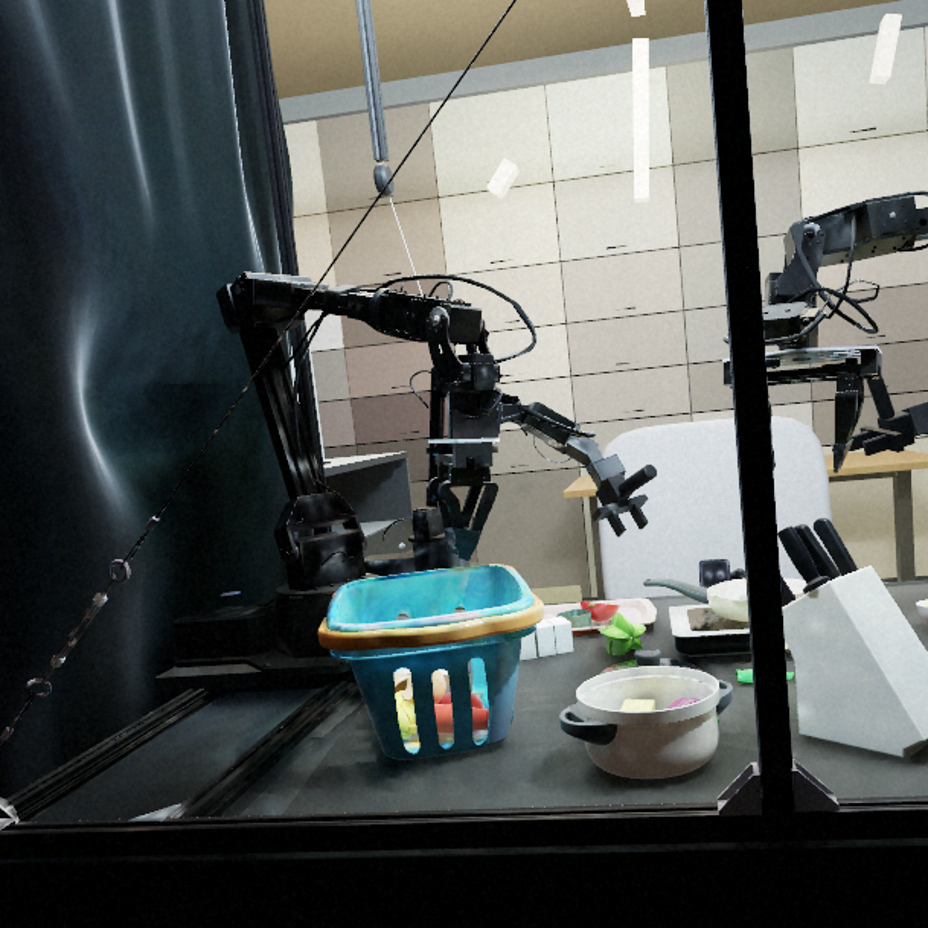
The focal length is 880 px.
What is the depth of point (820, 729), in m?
0.722
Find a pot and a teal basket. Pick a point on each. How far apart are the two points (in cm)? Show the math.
Pot: pixel (637, 748), depth ~ 67.0 cm
Teal basket: pixel (384, 637), depth ~ 70.4 cm
Offset across the image ~ 21.4 cm
Depth offset = 70.4 - 67.0 = 3.4 cm
Total distance = sqrt(offset across the image**2 + depth offset**2) = sqrt(21.4**2 + 3.4**2) = 21.7 cm
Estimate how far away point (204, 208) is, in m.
1.140
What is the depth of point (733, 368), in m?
0.536
